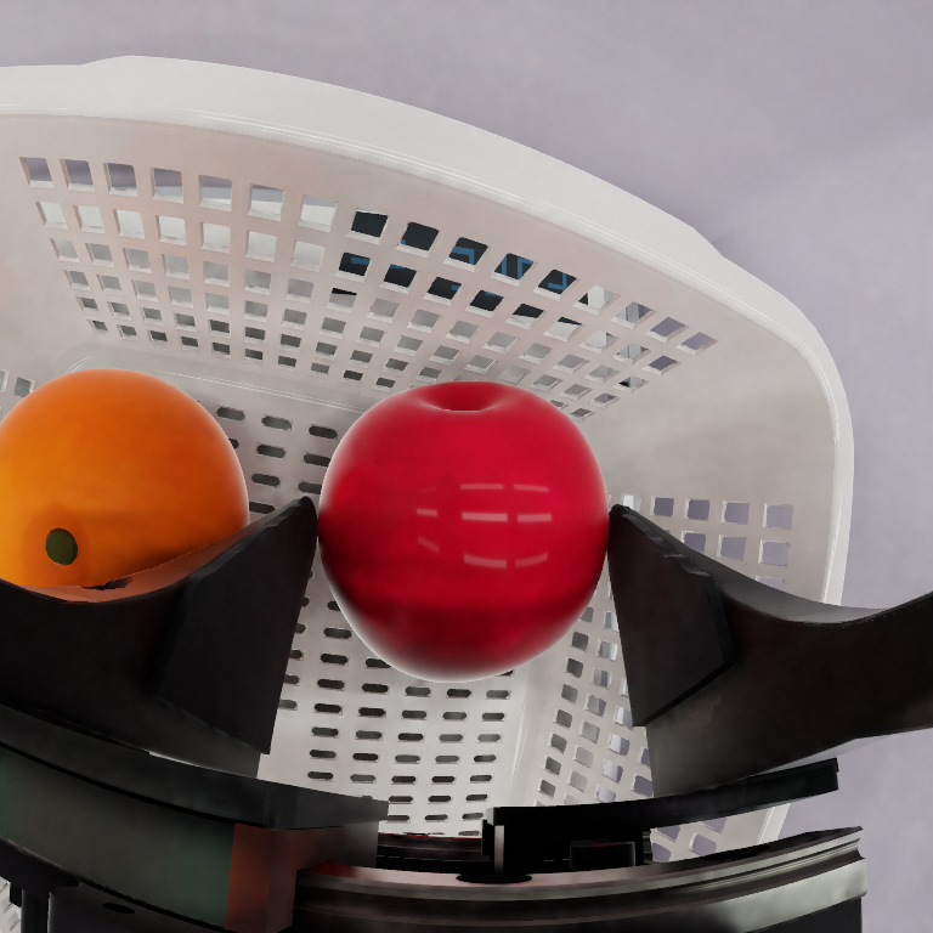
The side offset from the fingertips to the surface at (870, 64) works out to 127 mm right.
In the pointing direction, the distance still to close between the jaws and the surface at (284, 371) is 39 mm.
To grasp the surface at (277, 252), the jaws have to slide left.
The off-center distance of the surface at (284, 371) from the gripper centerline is 56 mm left.
